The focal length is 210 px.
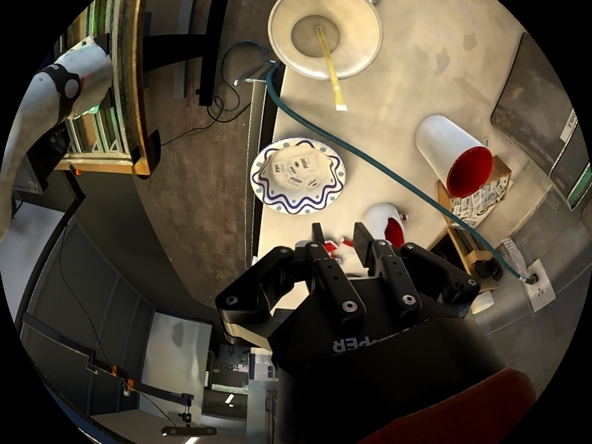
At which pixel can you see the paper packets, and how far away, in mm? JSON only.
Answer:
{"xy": [299, 166], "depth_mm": 328}

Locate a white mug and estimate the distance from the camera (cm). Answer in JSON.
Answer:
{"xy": [455, 168], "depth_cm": 25.8}

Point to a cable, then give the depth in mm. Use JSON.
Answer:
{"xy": [304, 123], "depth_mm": 241}

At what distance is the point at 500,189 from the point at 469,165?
17.0cm

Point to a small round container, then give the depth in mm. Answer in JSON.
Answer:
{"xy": [486, 303], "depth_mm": 318}

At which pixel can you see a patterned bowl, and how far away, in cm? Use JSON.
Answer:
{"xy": [267, 193], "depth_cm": 34.2}

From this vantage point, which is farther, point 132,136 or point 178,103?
point 178,103

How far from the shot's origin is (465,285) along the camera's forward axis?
0.250 ft

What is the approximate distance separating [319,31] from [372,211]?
329 millimetres

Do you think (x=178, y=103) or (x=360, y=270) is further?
(x=178, y=103)

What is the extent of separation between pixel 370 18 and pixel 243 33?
40.13 inches

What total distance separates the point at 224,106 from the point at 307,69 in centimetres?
108.2

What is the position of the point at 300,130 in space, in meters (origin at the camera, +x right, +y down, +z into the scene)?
(0.007, -0.135, 0.286)

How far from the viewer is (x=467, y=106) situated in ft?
0.724

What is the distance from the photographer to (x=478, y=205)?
11.72 inches

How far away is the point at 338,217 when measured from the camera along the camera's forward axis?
427 mm

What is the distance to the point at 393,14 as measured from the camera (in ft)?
0.471

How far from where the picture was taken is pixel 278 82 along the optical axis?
0.288 metres

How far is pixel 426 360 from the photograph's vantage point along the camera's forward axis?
0.029m

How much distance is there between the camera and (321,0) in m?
0.109

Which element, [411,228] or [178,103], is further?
[178,103]

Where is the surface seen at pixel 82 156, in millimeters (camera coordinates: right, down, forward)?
(-599, -185, 336)
